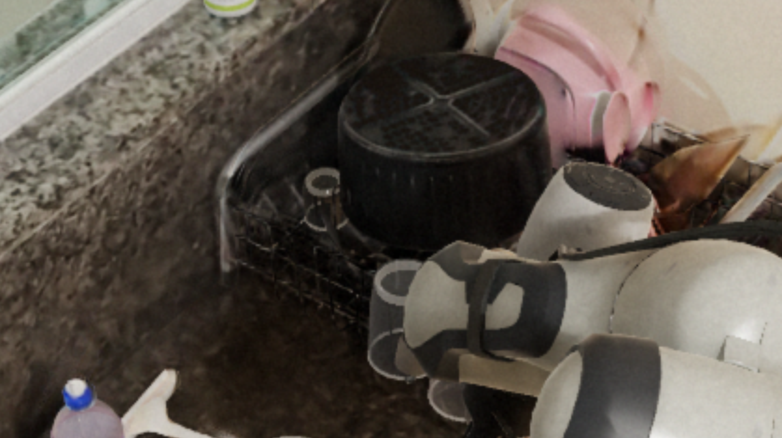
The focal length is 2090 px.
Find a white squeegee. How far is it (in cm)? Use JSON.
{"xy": [153, 410], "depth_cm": 201.3}
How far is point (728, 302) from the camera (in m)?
1.150
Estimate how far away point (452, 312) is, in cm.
142.4
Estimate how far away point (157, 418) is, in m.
2.007
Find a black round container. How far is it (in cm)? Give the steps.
Pixel: (478, 120)
Edge pixels: (338, 156), (550, 146)
Size in pixels = sqrt((550 - 338)**2 + (156 - 146)**2) = 212 px
Actual size ~ 20.5 cm
Depth = focal length * actual size / size in pixels = 2090 * 20.5 / 212 = 202.1 cm
